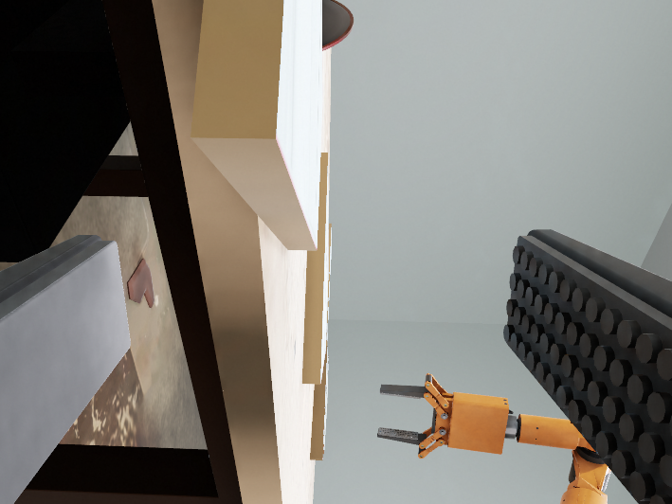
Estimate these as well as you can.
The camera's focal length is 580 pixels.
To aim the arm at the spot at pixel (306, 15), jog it zero centimetres to the left and six centimetres up.
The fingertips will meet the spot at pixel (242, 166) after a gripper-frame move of two centimetres to the left, two centimetres up and three centimetres forward.
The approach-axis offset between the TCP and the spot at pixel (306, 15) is ten centimetres.
